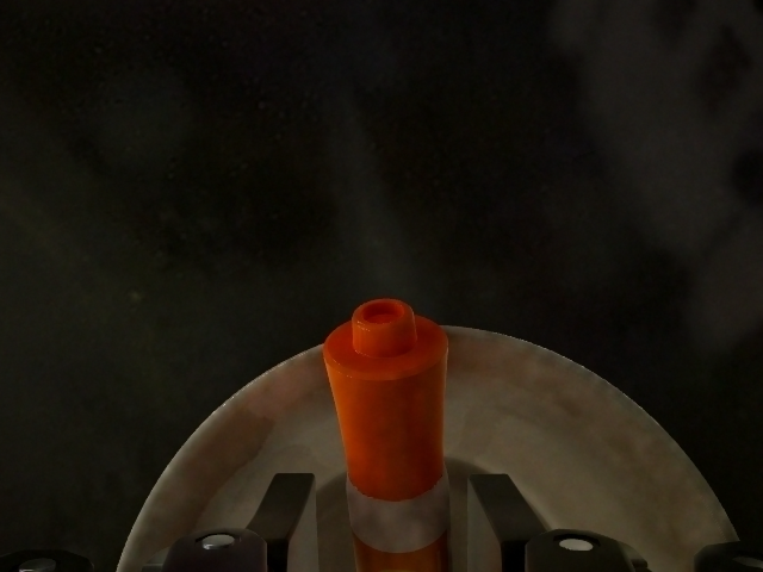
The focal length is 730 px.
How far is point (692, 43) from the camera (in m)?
0.253
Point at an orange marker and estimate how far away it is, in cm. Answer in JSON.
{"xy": [382, 535], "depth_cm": 11.4}
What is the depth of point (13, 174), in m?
0.238
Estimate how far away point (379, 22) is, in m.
0.259
